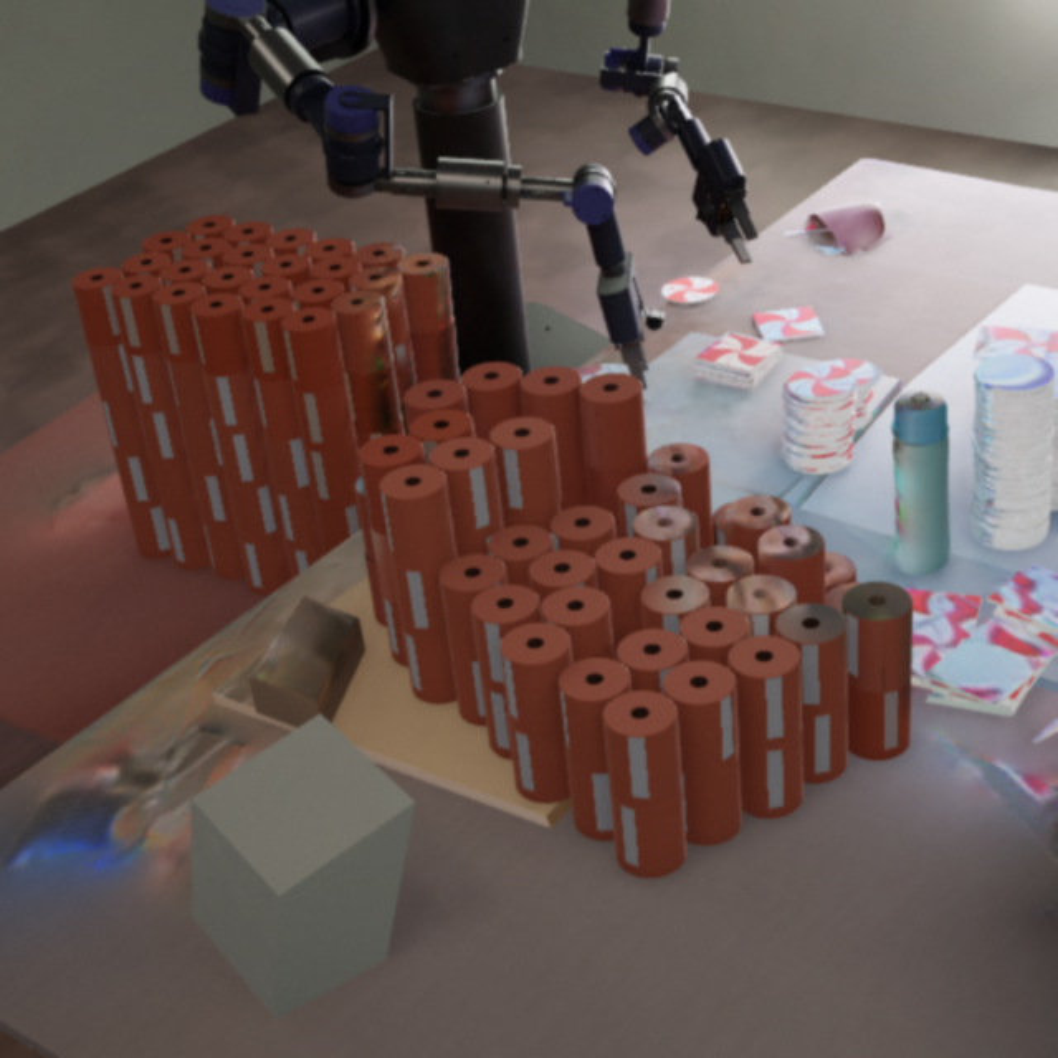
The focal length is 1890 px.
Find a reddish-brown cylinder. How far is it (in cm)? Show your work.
Pixel: (316, 361)
Edge pixels: (305, 307), (321, 391)
Size in the image = sqrt((321 - 305)**2 + (391 - 307)**2) = 86 px
Actual size ~ 12.5 cm
Depth = focal length * actual size / size in the image = 1890 * 12.5 / 86 = 274.7 cm
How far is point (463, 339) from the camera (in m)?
3.467
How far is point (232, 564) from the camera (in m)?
3.066
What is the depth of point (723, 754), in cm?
203.9
